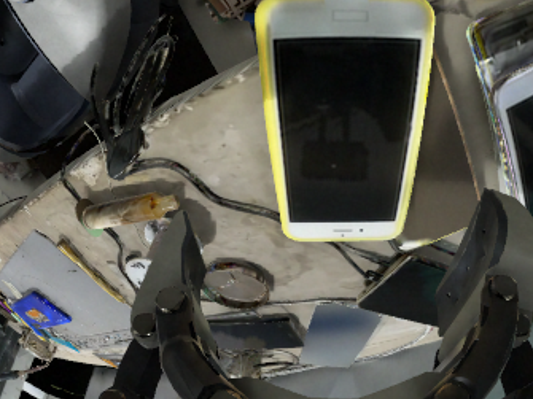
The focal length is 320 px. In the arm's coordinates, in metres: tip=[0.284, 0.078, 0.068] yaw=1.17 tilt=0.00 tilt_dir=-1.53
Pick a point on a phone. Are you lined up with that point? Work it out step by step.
Phone: pixel (312, 69)
Going straight down, the gripper lands at: (325, 155)
Gap right in the picture ≈ -0.007 m
Gap up in the picture ≈ 0.044 m
Picture right, in the arm's axes = (cos(yaw), sin(yaw)) = (cos(1.17), sin(1.17)) = (0.390, 0.921)
Picture up, in the arm's axes = (-sin(yaw), cos(yaw)) = (-0.921, 0.390)
Move = gap right * picture right + gap up * picture up = -0.007 * (0.390, 0.921) + 0.044 * (-0.921, 0.390) = (-0.043, 0.011) m
Goal = tip + move = (0.284, 0.078) + (-0.043, 0.011) = (0.241, 0.089) m
Length of the move = sqrt((-0.043)^2 + 0.011^2) = 0.044 m
Lined up (within 0.02 m)? 0.044 >= 0.02, so no
